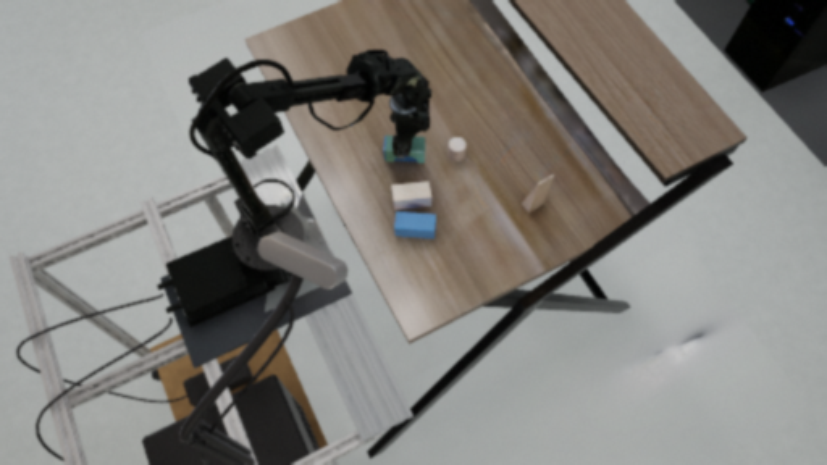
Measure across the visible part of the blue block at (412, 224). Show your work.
Physical span ≈ 6.3 cm
Edge pixels: (394, 223), (436, 226)
Span in the image = √((436 − 394)² + (226 − 223)²) = 42 px
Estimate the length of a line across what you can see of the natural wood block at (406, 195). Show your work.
Physical span ≈ 6.0 cm
Edge pixels: (392, 197), (431, 193)
Span in the image = √((431 − 392)² + (197 − 193)²) = 39 px
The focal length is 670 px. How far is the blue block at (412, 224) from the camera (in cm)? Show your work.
Distance = focal length × physical span ÷ span in the image = 670 × 6.3 ÷ 42 = 100.5 cm
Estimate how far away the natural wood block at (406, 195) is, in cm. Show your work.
Distance = focal length × physical span ÷ span in the image = 670 × 6.0 ÷ 39 = 103.1 cm
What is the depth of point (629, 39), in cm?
104.2
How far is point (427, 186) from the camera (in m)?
1.049
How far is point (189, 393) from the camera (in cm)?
145.3
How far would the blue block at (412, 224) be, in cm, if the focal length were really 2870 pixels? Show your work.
Distance = focal length × physical span ÷ span in the image = 2870 × 6.3 ÷ 42 = 430.5 cm
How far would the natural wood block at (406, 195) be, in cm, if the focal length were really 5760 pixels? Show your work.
Distance = focal length × physical span ÷ span in the image = 5760 × 6.0 ÷ 39 = 886.2 cm
